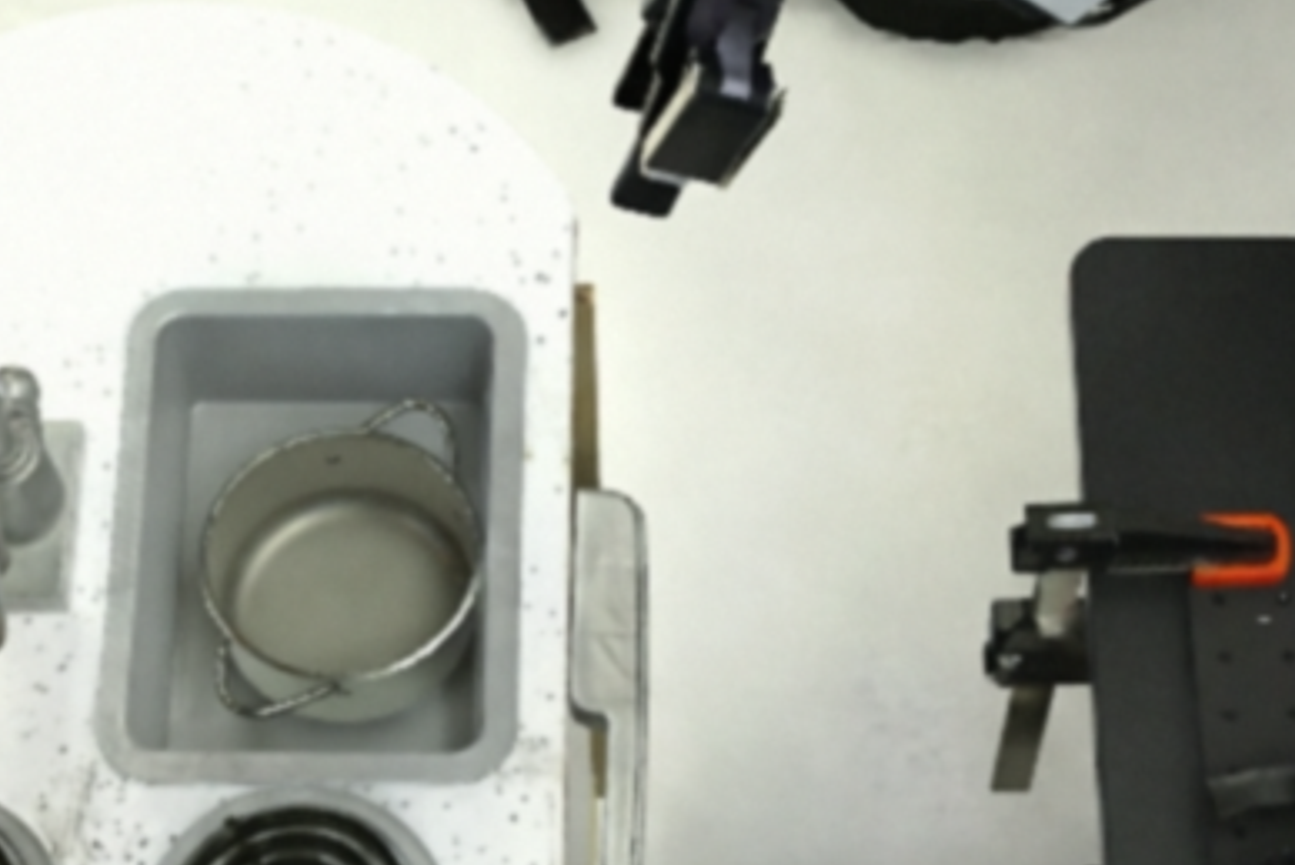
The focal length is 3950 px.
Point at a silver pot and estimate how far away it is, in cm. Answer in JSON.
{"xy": [328, 522], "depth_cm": 186.2}
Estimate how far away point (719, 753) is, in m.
2.336
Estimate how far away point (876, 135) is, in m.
2.551
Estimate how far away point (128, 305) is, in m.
1.856
